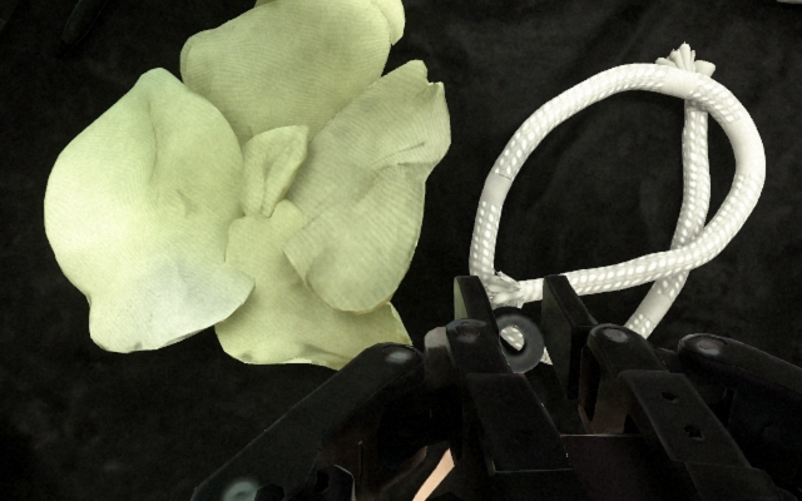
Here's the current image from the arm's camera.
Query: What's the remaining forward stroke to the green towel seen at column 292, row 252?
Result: approx. 6.9 cm
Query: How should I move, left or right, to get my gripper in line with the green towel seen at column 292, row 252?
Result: left
